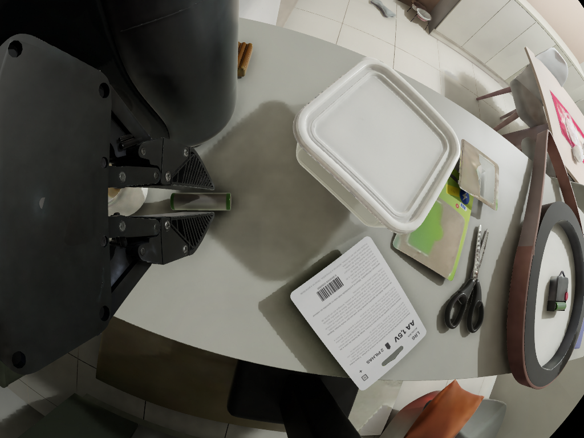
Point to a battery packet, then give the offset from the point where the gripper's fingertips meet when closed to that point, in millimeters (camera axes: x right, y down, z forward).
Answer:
[368, 301], offset (135, 83, 13)

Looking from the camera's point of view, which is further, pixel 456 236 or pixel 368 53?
pixel 368 53

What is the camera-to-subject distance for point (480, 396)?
0.929m

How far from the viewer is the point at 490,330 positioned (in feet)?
0.805

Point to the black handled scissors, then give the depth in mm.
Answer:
[474, 286], 241 mm

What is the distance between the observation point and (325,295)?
0.658 feet

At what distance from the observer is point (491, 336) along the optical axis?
24.5cm

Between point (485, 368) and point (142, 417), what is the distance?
157.5 cm

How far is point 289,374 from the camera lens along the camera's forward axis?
38.08 inches

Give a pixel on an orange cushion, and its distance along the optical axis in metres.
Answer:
(452, 412), 0.863 metres

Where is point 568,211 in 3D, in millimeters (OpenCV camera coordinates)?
(471, -12, 269)

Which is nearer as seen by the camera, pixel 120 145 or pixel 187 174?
pixel 120 145

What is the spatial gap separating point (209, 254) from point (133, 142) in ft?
0.398

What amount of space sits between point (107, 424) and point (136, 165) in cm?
143.3

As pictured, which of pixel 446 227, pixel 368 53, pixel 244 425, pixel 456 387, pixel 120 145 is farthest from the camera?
pixel 368 53

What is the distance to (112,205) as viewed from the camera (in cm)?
15.7

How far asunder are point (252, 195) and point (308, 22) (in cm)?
190.7

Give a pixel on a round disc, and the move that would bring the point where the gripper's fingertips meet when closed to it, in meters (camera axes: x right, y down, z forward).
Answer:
[547, 245], offset (0.470, 0.055, 0.079)

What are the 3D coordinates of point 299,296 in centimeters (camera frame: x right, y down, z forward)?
(0.6, 6.0, 19.7)

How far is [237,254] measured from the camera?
20.9 centimetres

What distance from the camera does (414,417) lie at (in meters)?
1.071
